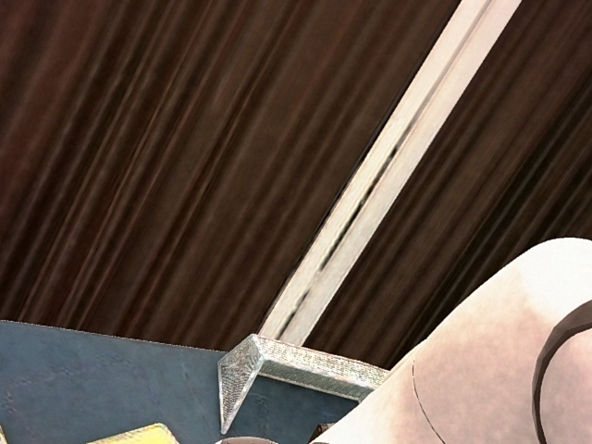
1. The mesh container at (257, 367) and point (437, 30): which is further from the camera?
Point (437, 30)
2. For this image, is point (591, 376) less than 0.2 meters away from the camera?
No
3. How far away from the viewer does point (304, 53) sit?
1.75 meters
4. Need depth of point (476, 315) from the camera.
0.66 meters
5. Please report the distance between the lens and point (369, 237).
1.96 meters
6. For this image, determine the depth of point (564, 67).
1.88 meters
7. What depth does the camera see point (477, 35) at?
1.77 meters
